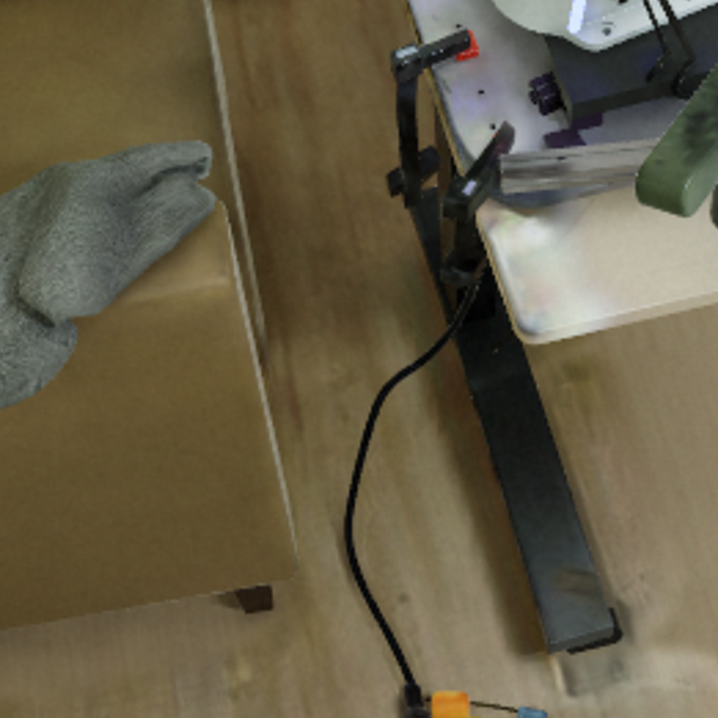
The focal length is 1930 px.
(1) Give the depth of the spot at (628, 557) relative to the camera. I need it in m.
Solution: 2.30
(2) depth of the grey cloth at (119, 215)
I need it in m.
Solution: 1.71
(3) What's the distance from my viewpoint to the spot at (650, 141)? I need it in m.
Solution: 1.65
(4) From this vantage point, how far off is the spot at (334, 350)? I need it in m.
Solution: 2.50
(5) Need depth of the spot at (56, 397) from the camera. I need it in m.
Solution: 1.78
(6) Tell me which of the spot at (42, 414) and the spot at (1, 103) is more distant from the lens.
Solution: spot at (1, 103)
